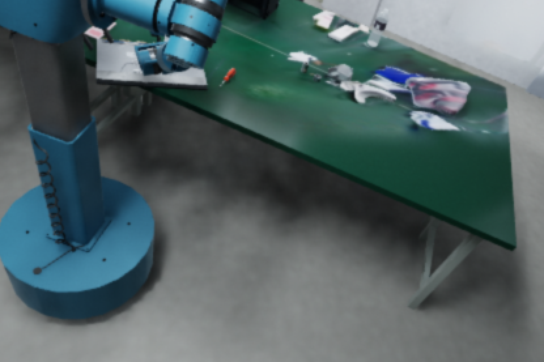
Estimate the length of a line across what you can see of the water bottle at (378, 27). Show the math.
Real span ≈ 20.3 cm
Endpoints: (371, 46), (386, 9)
Apparent span = √((386 − 371)² + (46 − 9)²) = 40 px
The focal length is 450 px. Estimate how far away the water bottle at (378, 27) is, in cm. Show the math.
Distance = focal length × real span ÷ apparent span = 450 × 20.3 ÷ 40 = 228.4 cm
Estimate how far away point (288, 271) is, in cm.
223.0
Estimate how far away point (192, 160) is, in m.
2.547
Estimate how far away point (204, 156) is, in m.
2.590
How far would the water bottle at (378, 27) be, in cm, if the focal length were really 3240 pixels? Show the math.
Distance = focal length × real span ÷ apparent span = 3240 × 20.3 ÷ 40 = 1644.3 cm
